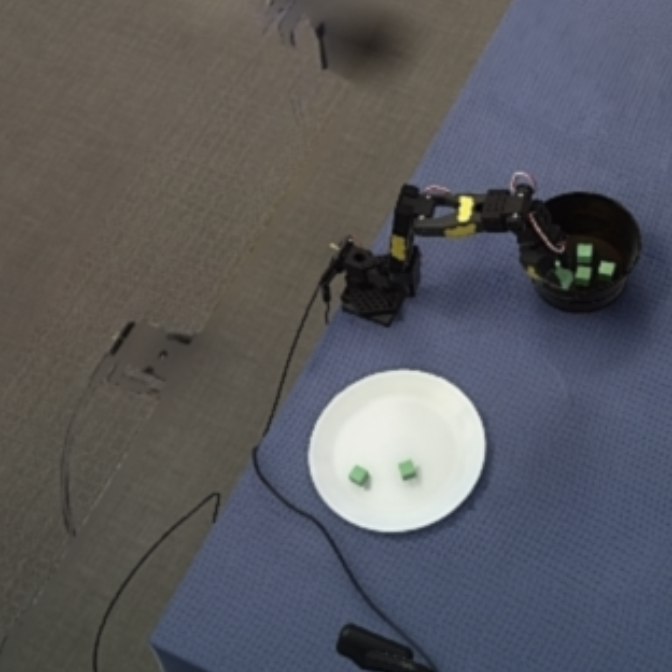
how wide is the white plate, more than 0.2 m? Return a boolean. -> True
